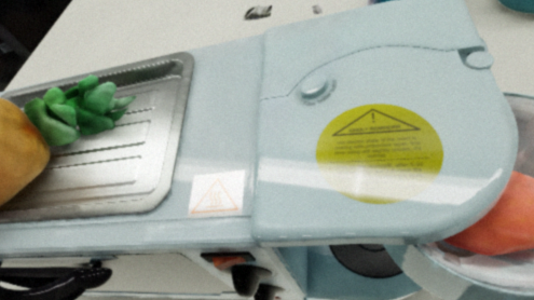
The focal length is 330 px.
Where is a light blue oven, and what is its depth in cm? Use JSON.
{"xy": [301, 163], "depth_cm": 19.0}
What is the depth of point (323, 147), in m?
0.191
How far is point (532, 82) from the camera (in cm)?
39.4
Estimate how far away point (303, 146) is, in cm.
19.5
